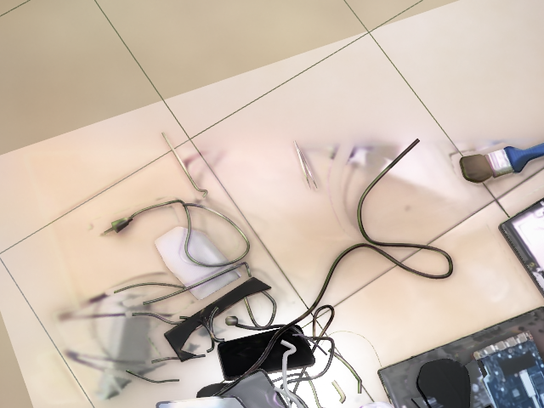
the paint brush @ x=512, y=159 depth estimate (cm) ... 210
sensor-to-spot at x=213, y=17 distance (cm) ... 216
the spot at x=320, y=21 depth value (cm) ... 217
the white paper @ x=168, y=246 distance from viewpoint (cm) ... 200
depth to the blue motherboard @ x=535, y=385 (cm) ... 196
